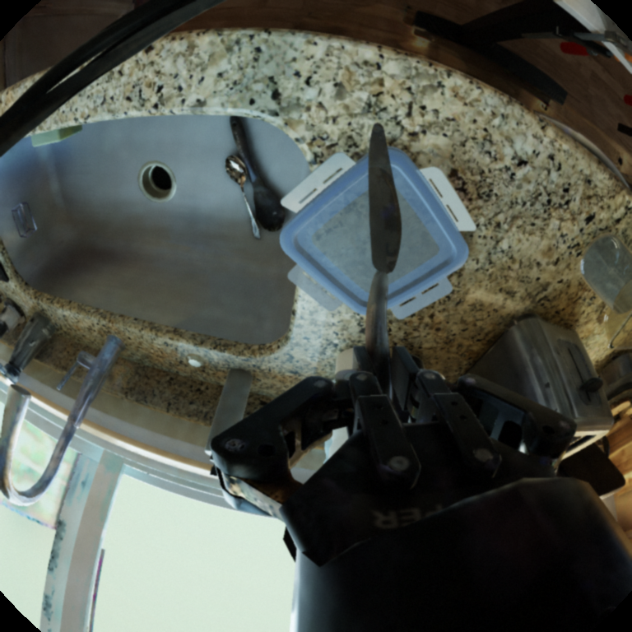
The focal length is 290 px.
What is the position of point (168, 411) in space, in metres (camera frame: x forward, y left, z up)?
(0.538, 0.316, -0.203)

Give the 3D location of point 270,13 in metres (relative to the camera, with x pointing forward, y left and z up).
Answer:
(0.624, 0.166, 1.100)

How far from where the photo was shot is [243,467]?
71mm

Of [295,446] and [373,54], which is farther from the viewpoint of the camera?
[373,54]

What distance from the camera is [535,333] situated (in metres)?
0.327

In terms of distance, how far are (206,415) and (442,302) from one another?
49.8 centimetres

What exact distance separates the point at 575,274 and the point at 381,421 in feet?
1.408

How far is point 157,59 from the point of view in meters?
0.176

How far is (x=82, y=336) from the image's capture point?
556 mm

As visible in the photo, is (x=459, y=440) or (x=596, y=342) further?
(x=596, y=342)

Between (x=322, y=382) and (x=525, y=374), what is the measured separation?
1.144ft

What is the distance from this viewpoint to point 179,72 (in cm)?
19.0

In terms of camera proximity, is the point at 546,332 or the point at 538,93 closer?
the point at 546,332

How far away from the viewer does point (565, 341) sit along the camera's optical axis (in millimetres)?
326

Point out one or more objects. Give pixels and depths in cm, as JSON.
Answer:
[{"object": "clear drinking glass", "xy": [600, 257], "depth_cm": 23.0}, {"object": "sink faucet", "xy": [10, 426], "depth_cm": 19.2}, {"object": "metal spoon", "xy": [238, 167], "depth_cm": 49.5}, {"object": "dinner knife", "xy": [383, 208], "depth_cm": 17.1}]

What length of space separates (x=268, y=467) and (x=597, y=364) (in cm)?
76.2

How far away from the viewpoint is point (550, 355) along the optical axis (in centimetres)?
29.7

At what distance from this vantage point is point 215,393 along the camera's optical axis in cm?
59.2
